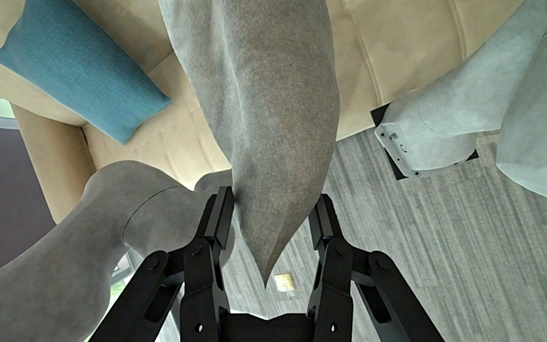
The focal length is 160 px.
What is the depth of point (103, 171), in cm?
24.1
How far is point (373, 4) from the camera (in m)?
0.432
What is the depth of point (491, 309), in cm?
74.6
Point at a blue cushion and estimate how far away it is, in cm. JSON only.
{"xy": [62, 53], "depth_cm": 46.8}
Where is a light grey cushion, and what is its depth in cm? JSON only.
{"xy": [244, 95], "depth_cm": 10.7}
